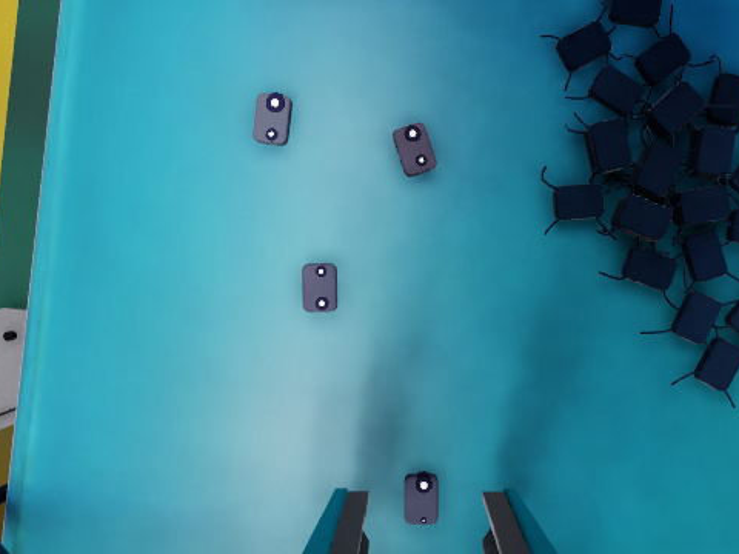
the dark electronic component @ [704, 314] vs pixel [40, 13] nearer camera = dark electronic component @ [704, 314]
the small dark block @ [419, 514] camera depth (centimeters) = 20.9
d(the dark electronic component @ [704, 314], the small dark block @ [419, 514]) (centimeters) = 13.3
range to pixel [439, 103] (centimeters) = 21.0
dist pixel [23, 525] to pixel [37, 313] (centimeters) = 8.2
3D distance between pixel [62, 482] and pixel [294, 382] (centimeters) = 9.8
